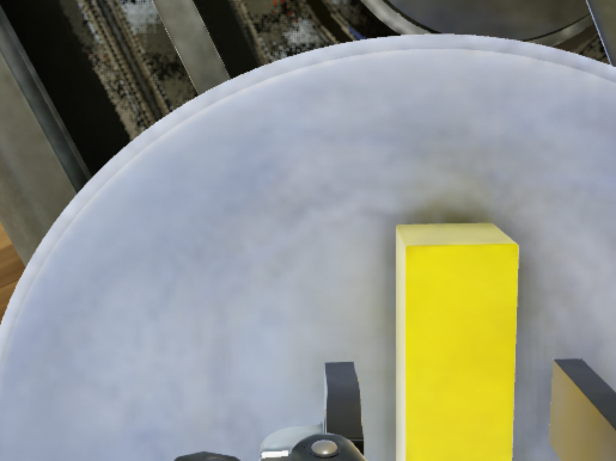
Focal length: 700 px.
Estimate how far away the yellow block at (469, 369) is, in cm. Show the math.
True size ~ 3.1 cm
Endpoints: (396, 369), (514, 369)
Apparent size = 514 - 396 = 118 px
Depth = focal length * true size / apparent size = 700 * 3.1 / 118 = 18.4 cm
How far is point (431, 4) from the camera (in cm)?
21.3
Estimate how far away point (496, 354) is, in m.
0.165
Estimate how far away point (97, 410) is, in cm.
17.1
